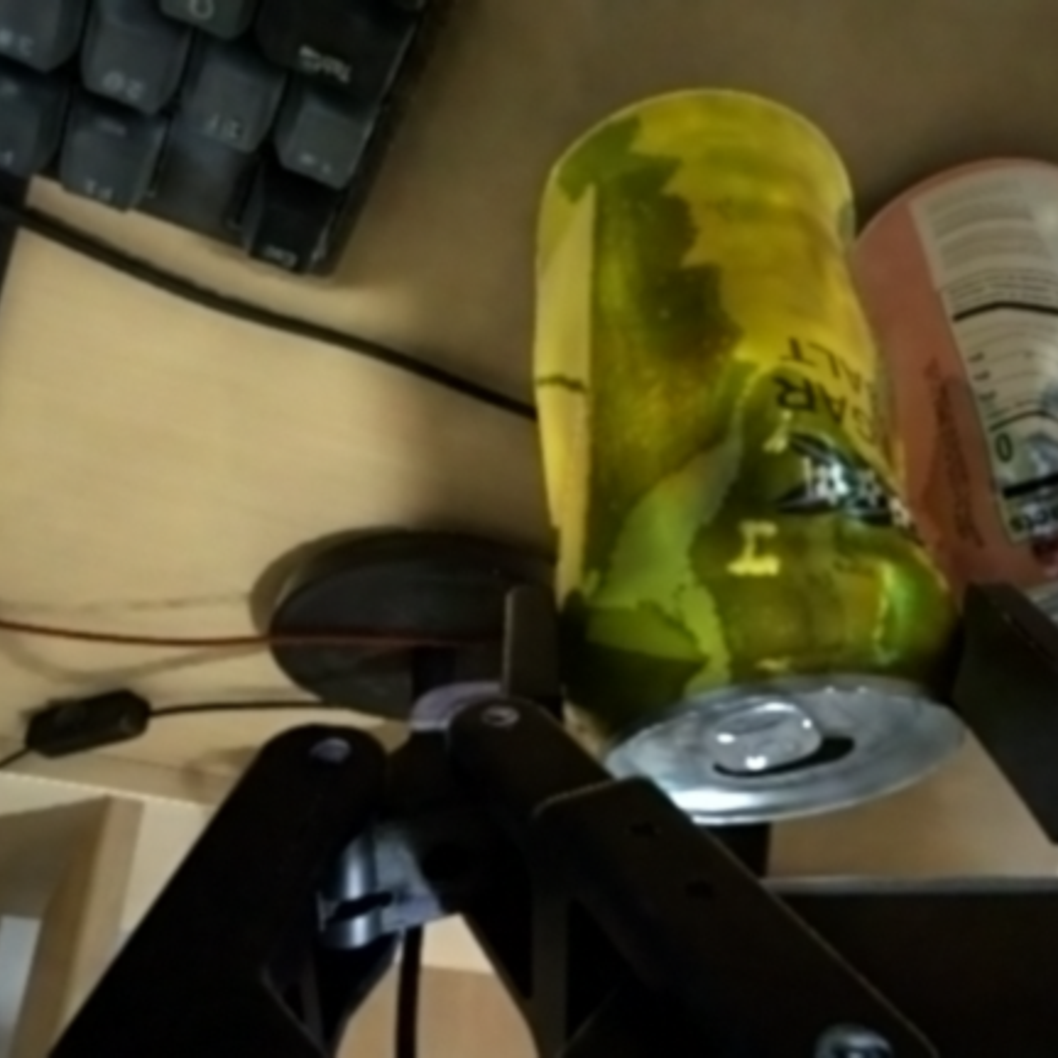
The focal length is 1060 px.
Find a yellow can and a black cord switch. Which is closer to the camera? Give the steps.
Yellow can: at (660, 255), depth ≈ 16.7 cm
Black cord switch: at (106, 721), depth ≈ 46.1 cm
Compare the depths: 16.7 < 46.1
Closer: yellow can
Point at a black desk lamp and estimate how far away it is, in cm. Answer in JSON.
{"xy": [388, 579], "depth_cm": 37.0}
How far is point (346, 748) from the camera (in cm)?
11.3
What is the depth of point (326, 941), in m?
0.113
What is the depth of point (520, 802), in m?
0.103
